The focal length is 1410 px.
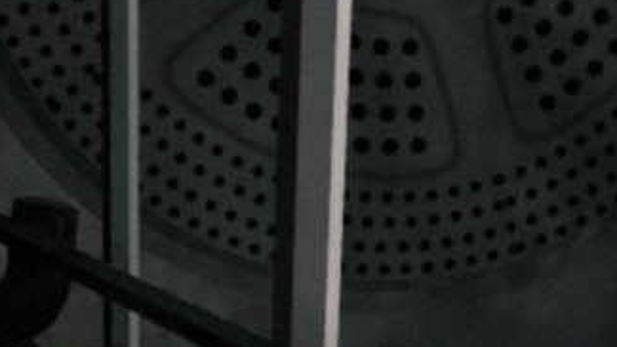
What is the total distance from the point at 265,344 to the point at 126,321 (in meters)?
0.031

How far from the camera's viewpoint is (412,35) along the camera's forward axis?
1.945 feet

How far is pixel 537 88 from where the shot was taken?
60.5 cm

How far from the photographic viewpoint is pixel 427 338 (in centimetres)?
63.4

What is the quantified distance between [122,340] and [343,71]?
53mm

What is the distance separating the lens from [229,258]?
2.001 feet

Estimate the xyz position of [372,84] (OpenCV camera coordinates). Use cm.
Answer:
(2.7, -3.7, 59.5)

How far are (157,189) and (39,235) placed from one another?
17.08 inches

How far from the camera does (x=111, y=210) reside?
14.7cm

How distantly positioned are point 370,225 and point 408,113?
0.051 metres

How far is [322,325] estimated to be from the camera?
0.368 ft

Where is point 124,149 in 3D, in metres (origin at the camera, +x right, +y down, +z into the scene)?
(-0.019, -0.002, 0.146)

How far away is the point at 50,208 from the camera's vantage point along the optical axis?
35.4cm

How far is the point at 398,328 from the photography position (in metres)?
0.634
